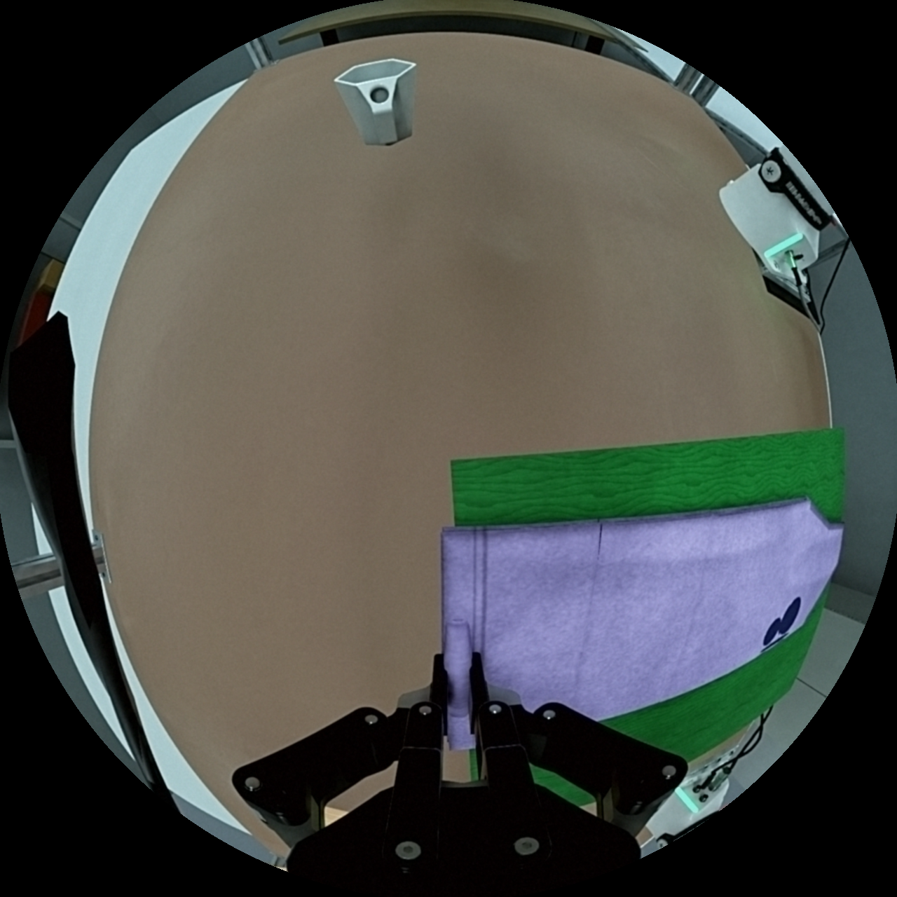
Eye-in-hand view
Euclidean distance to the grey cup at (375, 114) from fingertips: 0.440 m
